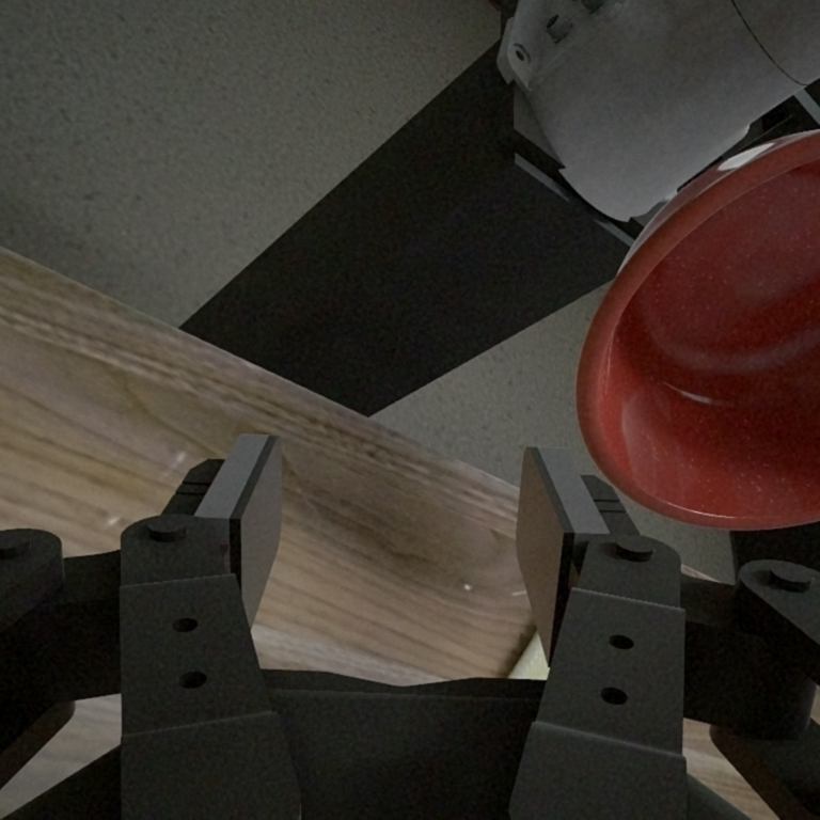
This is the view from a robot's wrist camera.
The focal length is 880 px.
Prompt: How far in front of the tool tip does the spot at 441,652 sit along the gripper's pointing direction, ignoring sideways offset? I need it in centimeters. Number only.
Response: 18.8

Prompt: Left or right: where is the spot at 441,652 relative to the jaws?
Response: right

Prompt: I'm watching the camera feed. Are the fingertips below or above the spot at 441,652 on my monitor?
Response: above

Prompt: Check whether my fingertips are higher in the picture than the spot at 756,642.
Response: yes

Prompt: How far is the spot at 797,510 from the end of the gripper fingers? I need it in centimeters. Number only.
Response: 23.1

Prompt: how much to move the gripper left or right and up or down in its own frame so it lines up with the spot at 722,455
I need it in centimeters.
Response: right by 12.4; down by 6.1

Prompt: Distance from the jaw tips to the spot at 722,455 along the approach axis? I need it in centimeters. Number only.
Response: 17.6

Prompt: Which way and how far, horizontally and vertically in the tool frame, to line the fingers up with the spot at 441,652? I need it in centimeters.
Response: right by 1.7; down by 15.9

